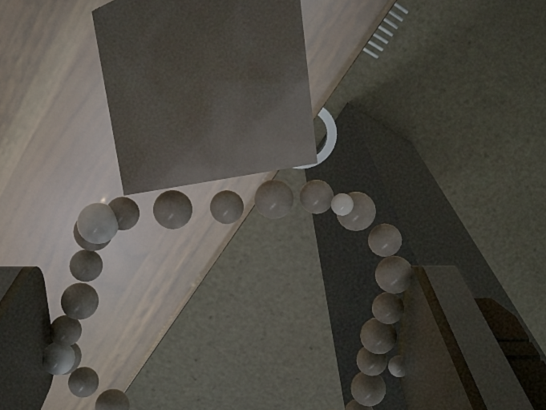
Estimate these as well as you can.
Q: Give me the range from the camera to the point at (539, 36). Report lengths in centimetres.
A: 118.2 cm
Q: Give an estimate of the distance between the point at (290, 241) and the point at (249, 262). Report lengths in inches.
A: 3.6 in
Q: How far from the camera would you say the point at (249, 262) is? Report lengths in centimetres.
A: 134.8 cm
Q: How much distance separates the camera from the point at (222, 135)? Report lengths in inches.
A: 3.8 in
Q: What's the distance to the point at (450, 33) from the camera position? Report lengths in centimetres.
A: 117.7 cm
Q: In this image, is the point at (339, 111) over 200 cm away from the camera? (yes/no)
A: no
